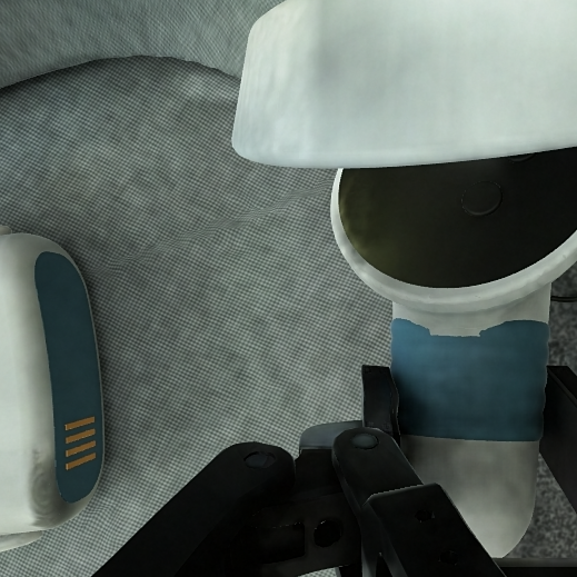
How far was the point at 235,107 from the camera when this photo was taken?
0.466 m

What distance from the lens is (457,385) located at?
0.145m

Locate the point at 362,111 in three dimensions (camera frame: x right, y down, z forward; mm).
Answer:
(10, -25, 95)

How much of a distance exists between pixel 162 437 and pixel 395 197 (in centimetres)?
32.5

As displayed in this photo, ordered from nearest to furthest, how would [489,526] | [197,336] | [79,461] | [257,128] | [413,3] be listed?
[413,3] < [257,128] < [489,526] < [79,461] < [197,336]

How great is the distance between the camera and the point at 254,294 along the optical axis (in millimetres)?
445

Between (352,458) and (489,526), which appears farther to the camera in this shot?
(489,526)

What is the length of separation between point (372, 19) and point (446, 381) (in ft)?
0.266

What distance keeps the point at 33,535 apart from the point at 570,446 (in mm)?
343

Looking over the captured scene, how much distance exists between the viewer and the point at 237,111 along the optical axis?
4.94 inches

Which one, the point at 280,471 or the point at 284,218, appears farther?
the point at 284,218

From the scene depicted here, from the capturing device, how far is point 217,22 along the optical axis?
433mm

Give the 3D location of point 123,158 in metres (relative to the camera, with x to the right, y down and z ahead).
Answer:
(-0.109, -0.087, 0.464)

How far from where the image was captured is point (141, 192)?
1.506 ft

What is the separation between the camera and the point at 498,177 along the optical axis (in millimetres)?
148

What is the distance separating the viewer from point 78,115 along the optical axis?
0.472 m

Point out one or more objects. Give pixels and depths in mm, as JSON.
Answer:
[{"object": "hand controller", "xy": [405, 91], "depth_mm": 91}]

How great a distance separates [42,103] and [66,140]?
0.033 m
